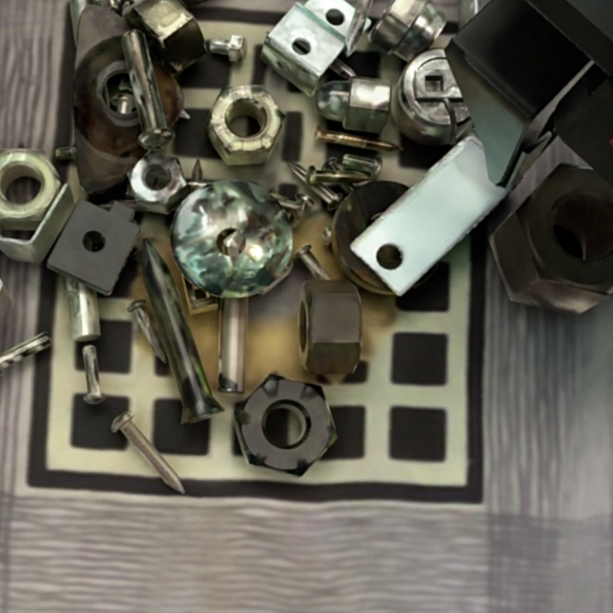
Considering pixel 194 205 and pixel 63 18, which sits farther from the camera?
pixel 63 18

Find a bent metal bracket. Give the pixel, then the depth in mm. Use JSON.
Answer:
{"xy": [290, 64], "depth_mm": 268}

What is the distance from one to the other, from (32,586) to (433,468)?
10.8 centimetres

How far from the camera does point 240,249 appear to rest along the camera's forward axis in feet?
0.837

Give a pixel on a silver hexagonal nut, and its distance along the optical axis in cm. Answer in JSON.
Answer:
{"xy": [161, 168], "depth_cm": 25.6}

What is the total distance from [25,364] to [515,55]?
0.481 ft

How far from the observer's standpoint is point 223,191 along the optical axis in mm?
254

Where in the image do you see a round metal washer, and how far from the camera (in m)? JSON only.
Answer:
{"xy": [196, 255], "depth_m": 0.250}

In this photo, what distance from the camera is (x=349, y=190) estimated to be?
0.269m

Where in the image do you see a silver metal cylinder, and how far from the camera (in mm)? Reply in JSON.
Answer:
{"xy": [226, 384], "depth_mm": 249}

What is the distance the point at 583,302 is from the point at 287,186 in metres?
0.085

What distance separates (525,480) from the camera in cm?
26.1

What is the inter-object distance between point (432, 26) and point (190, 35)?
6.5cm

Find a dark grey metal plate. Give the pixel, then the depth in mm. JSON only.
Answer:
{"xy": [72, 247], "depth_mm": 247}

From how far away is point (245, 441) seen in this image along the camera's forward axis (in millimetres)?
242

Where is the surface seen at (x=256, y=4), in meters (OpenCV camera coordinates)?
(-0.014, -0.086, 0.281)

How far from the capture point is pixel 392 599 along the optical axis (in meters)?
0.250

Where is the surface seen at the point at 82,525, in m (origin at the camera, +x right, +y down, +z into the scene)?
(-0.057, 0.056, 0.244)

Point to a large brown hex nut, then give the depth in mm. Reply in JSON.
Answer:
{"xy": [602, 242], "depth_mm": 260}

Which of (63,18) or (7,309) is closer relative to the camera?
(7,309)

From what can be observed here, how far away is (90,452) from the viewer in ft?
0.816

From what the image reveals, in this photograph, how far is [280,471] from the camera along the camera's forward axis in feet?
0.797
